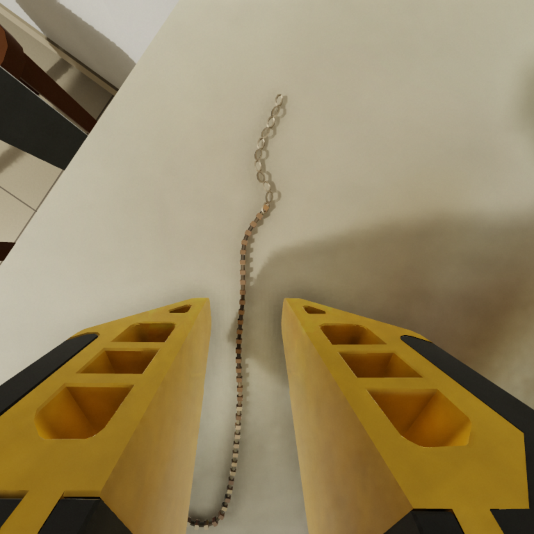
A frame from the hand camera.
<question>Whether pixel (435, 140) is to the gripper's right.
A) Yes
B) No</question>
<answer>A</answer>
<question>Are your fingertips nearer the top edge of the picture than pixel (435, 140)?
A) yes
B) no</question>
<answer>B</answer>
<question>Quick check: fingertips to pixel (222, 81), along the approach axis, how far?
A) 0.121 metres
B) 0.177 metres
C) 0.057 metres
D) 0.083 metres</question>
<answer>C</answer>
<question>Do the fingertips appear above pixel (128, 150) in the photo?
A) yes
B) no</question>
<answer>B</answer>
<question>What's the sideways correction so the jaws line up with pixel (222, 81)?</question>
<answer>0.008 metres to the left</answer>
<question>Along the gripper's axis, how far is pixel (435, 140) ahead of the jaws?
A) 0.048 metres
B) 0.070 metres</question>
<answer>A</answer>
